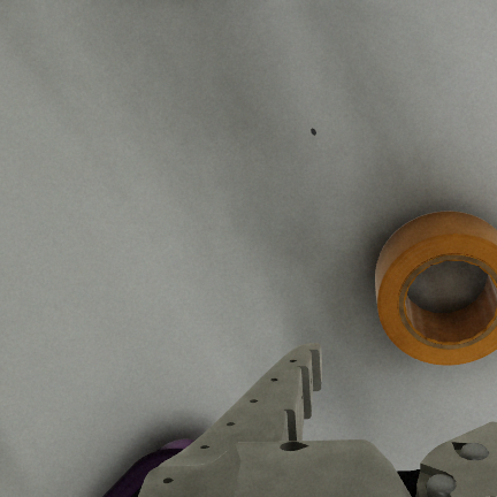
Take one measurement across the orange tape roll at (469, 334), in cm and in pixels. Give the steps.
Physical size ≈ 4.4 cm
Opposite edges: (440, 211), (459, 364)
Size in pixels = √((459 - 440)² + (364 - 211)²) = 154 px
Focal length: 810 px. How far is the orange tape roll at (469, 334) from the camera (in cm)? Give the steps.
Distance = focal length × physical size / size in pixels = 810 × 4.4 / 154 = 23.1 cm
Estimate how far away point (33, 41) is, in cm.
21.1
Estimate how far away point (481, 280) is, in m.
0.242
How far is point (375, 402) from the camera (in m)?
0.259
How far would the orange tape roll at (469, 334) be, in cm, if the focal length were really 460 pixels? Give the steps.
Distance = focal length × physical size / size in pixels = 460 × 4.4 / 154 = 13.1 cm
